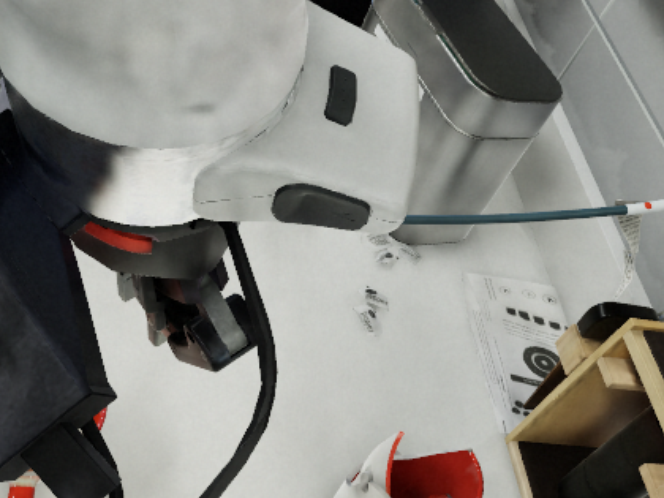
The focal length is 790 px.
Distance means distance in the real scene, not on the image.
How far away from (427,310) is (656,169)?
0.928ft

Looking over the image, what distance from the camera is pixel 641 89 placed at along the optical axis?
0.877m

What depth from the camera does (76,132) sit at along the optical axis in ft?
0.665

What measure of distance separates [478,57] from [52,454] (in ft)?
2.142

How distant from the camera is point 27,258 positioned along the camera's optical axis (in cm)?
23.0

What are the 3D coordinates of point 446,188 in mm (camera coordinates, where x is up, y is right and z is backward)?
(64, 121, -834)

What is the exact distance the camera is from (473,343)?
2.725 ft

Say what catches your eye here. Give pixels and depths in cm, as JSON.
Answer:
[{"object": "power cord", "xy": [625, 215], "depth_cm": 71.9}]

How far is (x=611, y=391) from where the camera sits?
0.700 meters

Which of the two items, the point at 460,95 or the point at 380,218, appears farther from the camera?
the point at 460,95

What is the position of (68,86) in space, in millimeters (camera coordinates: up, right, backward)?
(40, -64, -191)

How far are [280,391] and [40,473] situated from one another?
0.495 meters

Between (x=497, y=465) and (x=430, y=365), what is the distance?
0.372ft

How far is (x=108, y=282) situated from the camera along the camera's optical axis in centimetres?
71.8

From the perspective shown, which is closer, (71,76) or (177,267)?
(71,76)

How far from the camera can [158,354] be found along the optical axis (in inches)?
27.05

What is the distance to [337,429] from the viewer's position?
702mm
